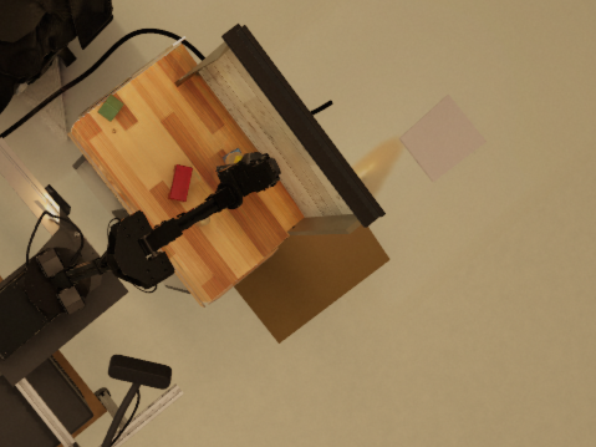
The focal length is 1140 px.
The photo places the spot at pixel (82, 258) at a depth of one hundred eighty-four centimetres.
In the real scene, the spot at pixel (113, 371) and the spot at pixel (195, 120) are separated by fifty-seven centimetres, point to point.
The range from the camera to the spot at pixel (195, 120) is two hundred one centimetres.
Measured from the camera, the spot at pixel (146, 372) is one hundred sixty centimetres away.
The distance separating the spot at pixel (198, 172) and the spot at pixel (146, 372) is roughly fifty-one centimetres.
